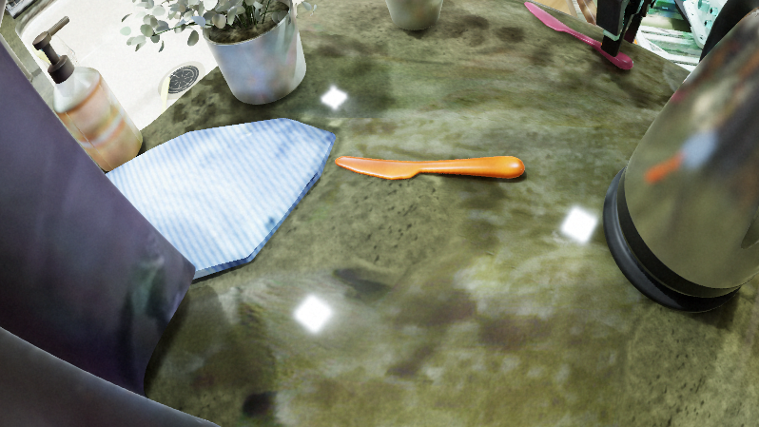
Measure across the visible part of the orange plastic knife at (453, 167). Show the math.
Physical size ~ 16.4 cm
Edge pixels: (343, 167), (525, 167)
Size in pixels = 525 - 343 = 182 px
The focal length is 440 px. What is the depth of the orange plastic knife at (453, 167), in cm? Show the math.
Distance from the camera = focal length * physical size / size in pixels = 440 * 16.4 / 182 = 39.6 cm
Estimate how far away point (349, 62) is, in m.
0.49
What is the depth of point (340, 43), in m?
0.51
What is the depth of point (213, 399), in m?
0.29
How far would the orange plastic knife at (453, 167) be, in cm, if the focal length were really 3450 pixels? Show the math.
Distance from the camera = focal length * physical size / size in pixels = 3450 * 16.4 / 182 = 310.9 cm
